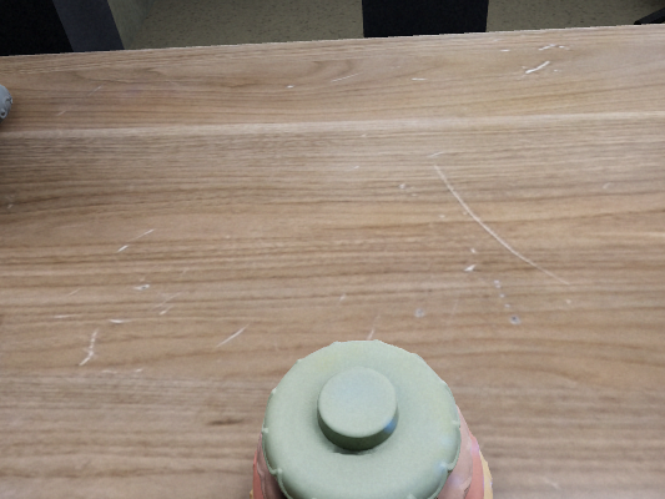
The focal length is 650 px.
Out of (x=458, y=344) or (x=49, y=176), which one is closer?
(x=458, y=344)

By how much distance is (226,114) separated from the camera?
0.455 m

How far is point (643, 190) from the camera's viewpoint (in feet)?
1.209

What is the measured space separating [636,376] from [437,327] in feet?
0.293

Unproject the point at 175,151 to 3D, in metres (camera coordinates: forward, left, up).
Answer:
(0.431, 0.105, 0.065)

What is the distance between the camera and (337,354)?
0.231 metres

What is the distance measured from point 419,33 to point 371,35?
2.22 inches

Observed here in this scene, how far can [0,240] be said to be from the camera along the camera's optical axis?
0.386 metres

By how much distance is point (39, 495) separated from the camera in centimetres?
27.4

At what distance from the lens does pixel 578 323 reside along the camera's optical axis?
31.2 centimetres

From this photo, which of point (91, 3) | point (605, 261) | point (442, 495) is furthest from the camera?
point (91, 3)

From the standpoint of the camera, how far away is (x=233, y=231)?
1.228ft

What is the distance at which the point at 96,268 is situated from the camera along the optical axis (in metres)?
0.363

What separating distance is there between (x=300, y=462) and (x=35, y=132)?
36.0 centimetres

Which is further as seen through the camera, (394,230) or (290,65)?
(290,65)

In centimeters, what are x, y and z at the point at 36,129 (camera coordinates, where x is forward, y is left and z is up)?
(46.4, 21.4, 8.7)

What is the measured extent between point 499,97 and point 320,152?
0.129 m

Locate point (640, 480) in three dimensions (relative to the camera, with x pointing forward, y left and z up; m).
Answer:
(0.259, -0.121, -0.091)

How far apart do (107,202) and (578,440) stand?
29.5 cm

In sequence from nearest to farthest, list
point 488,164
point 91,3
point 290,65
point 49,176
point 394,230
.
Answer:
1. point 394,230
2. point 488,164
3. point 49,176
4. point 290,65
5. point 91,3

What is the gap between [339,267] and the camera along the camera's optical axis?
0.348 meters

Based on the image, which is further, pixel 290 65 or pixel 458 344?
pixel 290 65
